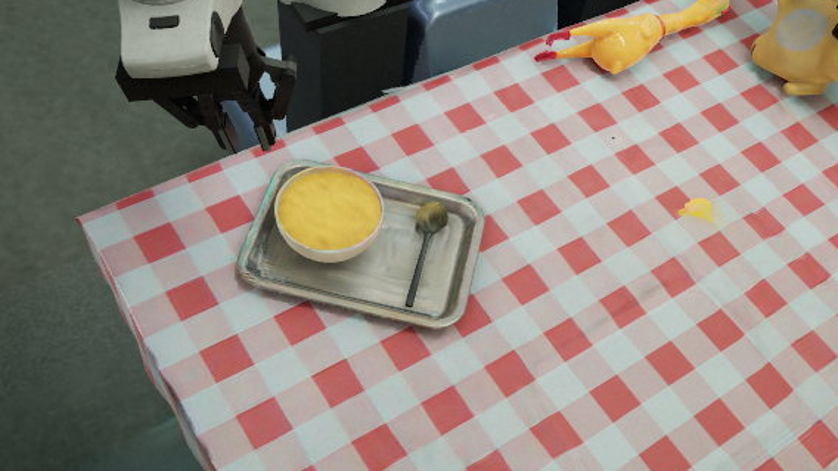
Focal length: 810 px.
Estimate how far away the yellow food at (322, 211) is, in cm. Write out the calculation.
Real size: about 10.8 cm
Opposite edges: (279, 211), (380, 211)
Size in the image = 380 - 279 = 101 px
Depth = focal length * real size / size in the image = 810 * 10.8 / 101 = 86.6 cm
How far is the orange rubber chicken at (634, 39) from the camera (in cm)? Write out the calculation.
Real size: about 5.9 cm
Opposite edges: (629, 17), (639, 60)
Size in the image = sqrt((639 - 629)^2 + (60 - 17)^2) = 44 px
Depth = focal length * real size / size in the image = 810 * 5.9 / 44 = 108.6 cm
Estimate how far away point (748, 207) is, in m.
1.03
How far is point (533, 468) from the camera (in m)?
0.80
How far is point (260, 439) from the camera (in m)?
0.78
